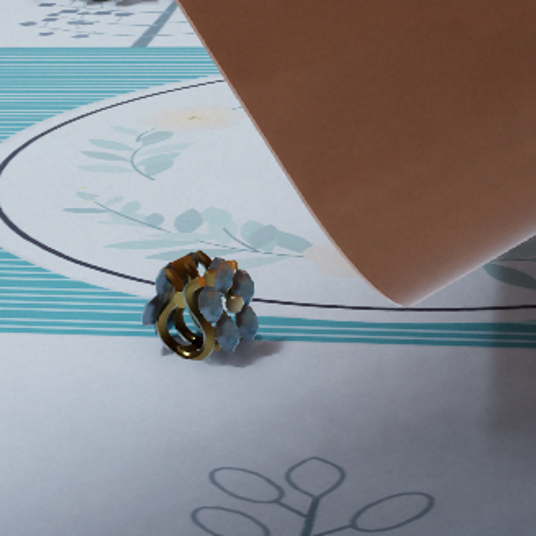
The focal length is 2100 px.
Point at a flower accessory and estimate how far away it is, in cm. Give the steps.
Location: (197, 294)
Opposite edges: (142, 312), (252, 299)
Size in pixels = sqrt((252 - 142)^2 + (312 - 299)^2) = 111 px
Physical size: about 1.9 cm
Distance = focal length * physical size / size in pixels = 2100 * 1.9 / 111 = 35.9 cm
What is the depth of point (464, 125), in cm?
28.8
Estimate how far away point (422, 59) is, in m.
0.285
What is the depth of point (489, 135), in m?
0.288
